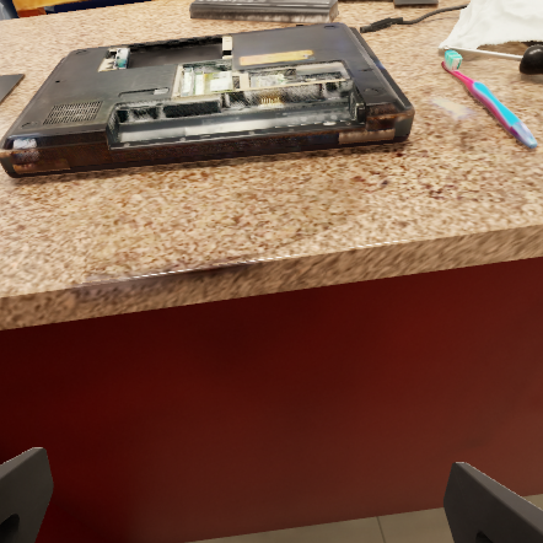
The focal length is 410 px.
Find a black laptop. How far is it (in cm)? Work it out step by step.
Location: (343, 74)
Edges: (19, 115), (394, 80)
Size in pixels = sqrt((394 - 19)**2 + (115 - 80)**2) = 377 px
Real size ~ 32.6 cm
Depth = focal length * real size / size in pixels = 410 * 32.6 / 377 = 35.5 cm
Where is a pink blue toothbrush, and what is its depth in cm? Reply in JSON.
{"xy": [506, 118], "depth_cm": 34.4}
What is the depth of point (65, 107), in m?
0.369
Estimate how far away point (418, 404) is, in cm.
53.4
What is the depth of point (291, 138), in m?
0.335
